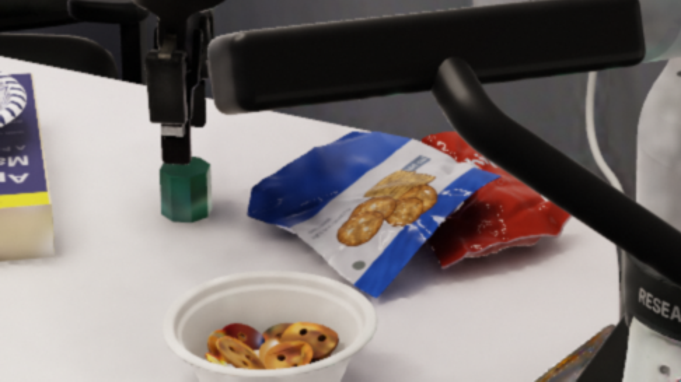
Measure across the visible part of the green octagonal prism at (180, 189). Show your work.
Actual size ≈ 4.0 cm
Edge pixels: (159, 189), (211, 189)
Apparent size = 211 − 159 = 52 px
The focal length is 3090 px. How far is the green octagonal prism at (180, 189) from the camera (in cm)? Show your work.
Distance from the camera = focal length × actual size / apparent size = 3090 × 4.0 / 52 = 237.7 cm
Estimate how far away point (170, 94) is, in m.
2.27
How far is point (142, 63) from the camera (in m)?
3.23
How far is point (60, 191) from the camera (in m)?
2.42
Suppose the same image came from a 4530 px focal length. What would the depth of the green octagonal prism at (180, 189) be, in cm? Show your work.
Distance from the camera = focal length × actual size / apparent size = 4530 × 4.0 / 52 = 348.5 cm
